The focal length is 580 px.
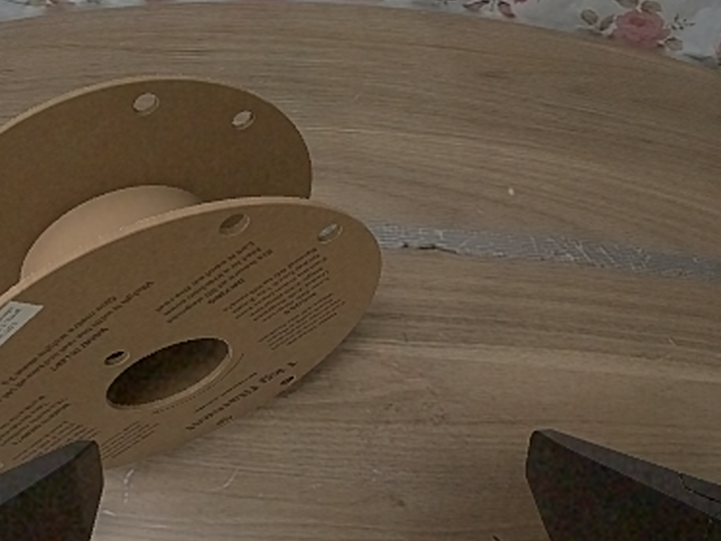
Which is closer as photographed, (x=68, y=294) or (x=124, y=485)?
(x=68, y=294)

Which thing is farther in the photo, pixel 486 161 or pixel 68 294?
pixel 486 161

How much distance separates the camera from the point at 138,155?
0.203 metres

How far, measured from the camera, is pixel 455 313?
359 millimetres

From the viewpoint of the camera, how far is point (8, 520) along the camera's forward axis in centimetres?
6.3

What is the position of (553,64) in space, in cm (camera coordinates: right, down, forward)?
(18.0, -18.9, 49.1)

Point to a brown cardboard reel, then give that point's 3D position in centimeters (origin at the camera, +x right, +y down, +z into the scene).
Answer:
(130, 244), at (-6.0, -0.8, 14.4)

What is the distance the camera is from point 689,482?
0.248ft

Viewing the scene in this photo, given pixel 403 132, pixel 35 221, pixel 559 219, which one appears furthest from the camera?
pixel 403 132

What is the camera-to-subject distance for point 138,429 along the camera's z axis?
0.250 meters

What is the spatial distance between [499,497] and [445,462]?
3.8cm

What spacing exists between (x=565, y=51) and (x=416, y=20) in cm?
14.2

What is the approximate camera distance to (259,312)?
218 millimetres

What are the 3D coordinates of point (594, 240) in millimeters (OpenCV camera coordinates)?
(169, -24, 397)

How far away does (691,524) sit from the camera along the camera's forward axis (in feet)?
0.214

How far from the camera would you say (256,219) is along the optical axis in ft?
0.549

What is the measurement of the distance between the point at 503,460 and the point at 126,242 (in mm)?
254

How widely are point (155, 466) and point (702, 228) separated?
436 millimetres
